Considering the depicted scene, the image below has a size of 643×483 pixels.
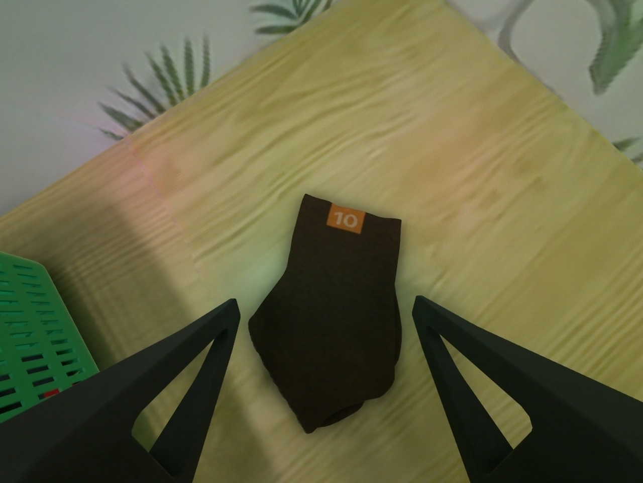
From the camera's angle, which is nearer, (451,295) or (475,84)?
(451,295)

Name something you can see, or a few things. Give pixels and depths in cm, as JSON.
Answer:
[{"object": "brown sock", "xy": [332, 353], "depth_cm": 13.9}]

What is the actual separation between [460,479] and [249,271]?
199mm

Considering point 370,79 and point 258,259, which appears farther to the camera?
point 370,79

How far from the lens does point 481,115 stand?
0.18 metres

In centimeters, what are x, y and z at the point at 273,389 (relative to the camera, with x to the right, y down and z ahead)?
(-3.4, 10.4, 14.4)

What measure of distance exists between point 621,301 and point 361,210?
0.671 ft

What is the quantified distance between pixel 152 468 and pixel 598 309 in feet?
0.89

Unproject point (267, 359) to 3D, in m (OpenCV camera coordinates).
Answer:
(-0.036, 0.078, 0.135)

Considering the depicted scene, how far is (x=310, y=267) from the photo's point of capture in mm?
149

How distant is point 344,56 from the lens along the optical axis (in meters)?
0.20

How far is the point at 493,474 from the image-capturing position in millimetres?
64

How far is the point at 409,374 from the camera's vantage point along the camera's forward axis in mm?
145

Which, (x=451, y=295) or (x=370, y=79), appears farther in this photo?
(x=370, y=79)

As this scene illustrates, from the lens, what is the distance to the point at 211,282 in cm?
15.8

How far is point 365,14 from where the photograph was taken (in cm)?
20.8

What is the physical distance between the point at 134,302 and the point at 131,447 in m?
0.14

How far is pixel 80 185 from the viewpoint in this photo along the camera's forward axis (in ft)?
0.57
